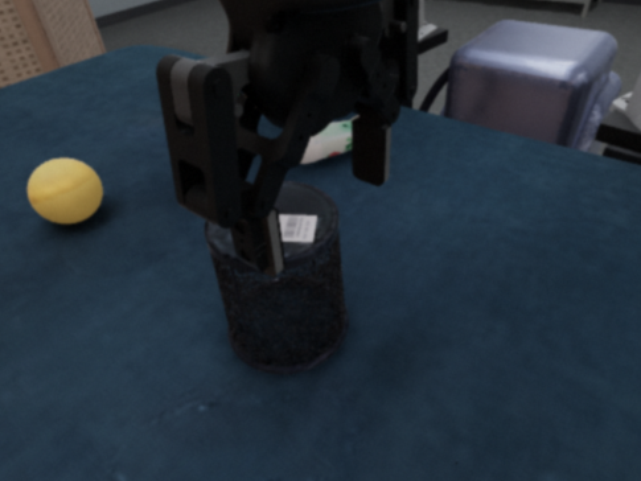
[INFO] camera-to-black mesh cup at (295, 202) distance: 29.0 centimetres
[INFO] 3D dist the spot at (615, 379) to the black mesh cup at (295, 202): 23.3 centimetres
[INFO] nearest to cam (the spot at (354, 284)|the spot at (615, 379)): the spot at (615, 379)
